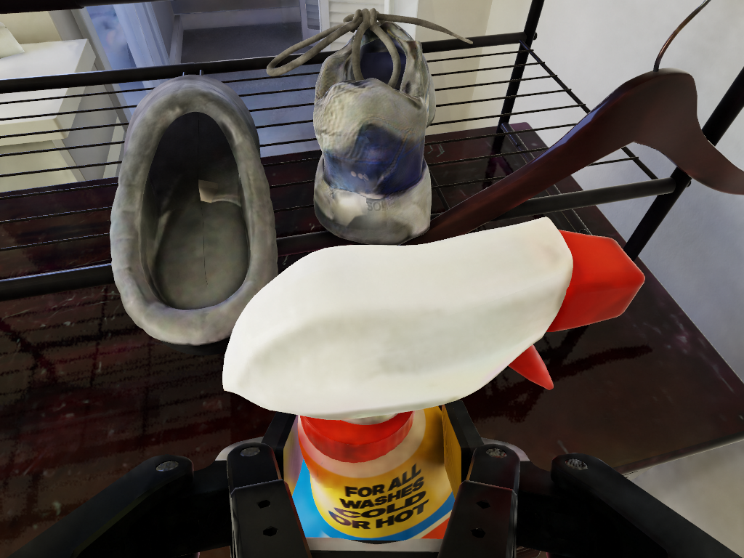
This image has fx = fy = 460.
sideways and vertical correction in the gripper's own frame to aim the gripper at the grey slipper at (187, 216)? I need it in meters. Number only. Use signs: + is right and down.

(-0.125, -0.078)

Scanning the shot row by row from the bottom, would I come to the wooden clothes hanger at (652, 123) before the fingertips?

no

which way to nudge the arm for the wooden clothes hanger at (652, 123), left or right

right

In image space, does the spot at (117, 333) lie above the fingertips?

yes

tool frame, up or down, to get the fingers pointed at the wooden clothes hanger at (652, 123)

up

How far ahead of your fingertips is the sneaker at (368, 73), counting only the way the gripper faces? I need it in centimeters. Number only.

21.2

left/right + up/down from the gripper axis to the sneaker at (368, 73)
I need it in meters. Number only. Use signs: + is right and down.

(-0.004, -0.190)

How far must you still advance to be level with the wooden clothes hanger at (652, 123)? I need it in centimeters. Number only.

14.6

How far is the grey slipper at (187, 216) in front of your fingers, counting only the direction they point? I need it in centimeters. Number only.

15.1

